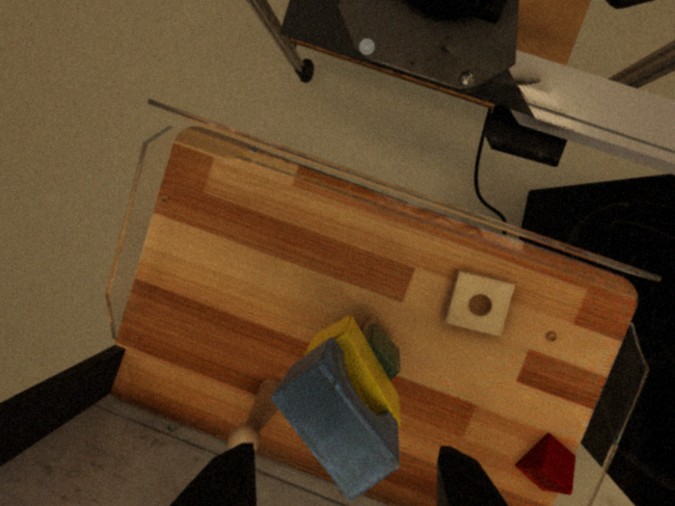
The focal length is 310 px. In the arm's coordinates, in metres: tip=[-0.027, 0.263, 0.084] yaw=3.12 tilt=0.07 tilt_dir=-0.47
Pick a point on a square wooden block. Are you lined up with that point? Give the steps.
Square wooden block: pixel (479, 322)
Going straight down, the gripper lands at: (373, 304)
Offset right in the picture ~ 0.082 m
Offset up in the picture ~ -0.009 m
Picture right, in the arm's axes = (cos(yaw), sin(yaw)) = (cos(3.12), sin(3.12)) = (-1.000, 0.022)
Picture up, in the arm's axes = (-sin(yaw), cos(yaw)) = (-0.022, -1.000)
Move = offset right * picture right + offset up * picture up = 0.082 * (-1.000, 0.022) + (-0.009) * (-0.022, -1.000) = (-0.082, 0.011) m
Goal = tip + move = (-0.027, 0.263) + (-0.082, 0.011) = (-0.109, 0.274) m
Distance to move = sqrt((-0.082)**2 + 0.011**2) = 0.083 m
Lined up (within 0.02 m)? 0.083 >= 0.02, so no
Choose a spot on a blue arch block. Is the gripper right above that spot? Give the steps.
Blue arch block: pixel (303, 391)
Going straight down, the gripper lands at: (373, 304)
Offset right in the picture ~ -0.027 m
Offset up in the picture ~ -0.004 m
Picture right, in the arm's axes = (cos(yaw), sin(yaw)) = (cos(3.12), sin(3.12)) = (-1.000, 0.022)
Picture up, in the arm's axes = (-sin(yaw), cos(yaw)) = (-0.022, -1.000)
Move = offset right * picture right + offset up * picture up = -0.027 * (-1.000, 0.022) + (-0.004) * (-0.022, -1.000) = (0.027, 0.003) m
Goal = tip + move = (-0.027, 0.263) + (0.027, 0.003) = (0.000, 0.266) m
Distance to move = sqrt(0.027**2 + 0.003**2) = 0.027 m
Lined up (within 0.02 m)? 0.027 >= 0.02, so no
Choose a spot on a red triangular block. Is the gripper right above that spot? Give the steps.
Red triangular block: pixel (548, 456)
Going straight down, the gripper lands at: (373, 304)
Offset right in the picture ~ 0.135 m
Offset up in the picture ~ -0.113 m
Picture right, in the arm's axes = (cos(yaw), sin(yaw)) = (cos(3.12), sin(3.12)) = (-1.000, 0.022)
Picture up, in the arm's axes = (-sin(yaw), cos(yaw)) = (-0.022, -1.000)
Move = offset right * picture right + offset up * picture up = 0.135 * (-1.000, 0.022) + (-0.113) * (-0.022, -1.000) = (-0.133, 0.116) m
Goal = tip + move = (-0.027, 0.263) + (-0.133, 0.116) = (-0.160, 0.379) m
Distance to move = sqrt((-0.133)**2 + 0.116**2) = 0.176 m
Lined up (within 0.02 m)? 0.176 >= 0.02, so no
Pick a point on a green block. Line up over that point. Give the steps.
Green block: pixel (391, 366)
Going straight down, the gripper lands at: (373, 304)
Offset right in the picture ~ 0.013 m
Offset up in the picture ~ -0.022 m
Picture right, in the arm's axes = (cos(yaw), sin(yaw)) = (cos(3.12), sin(3.12)) = (-1.000, 0.022)
Picture up, in the arm's axes = (-sin(yaw), cos(yaw)) = (-0.022, -1.000)
Move = offset right * picture right + offset up * picture up = 0.013 * (-1.000, 0.022) + (-0.022) * (-0.022, -1.000) = (-0.013, 0.022) m
Goal = tip + move = (-0.027, 0.263) + (-0.013, 0.022) = (-0.040, 0.285) m
Distance to move = sqrt((-0.013)**2 + 0.022**2) = 0.026 m
Lined up already (within 0.02 m)? 0.026 >= 0.02, so no
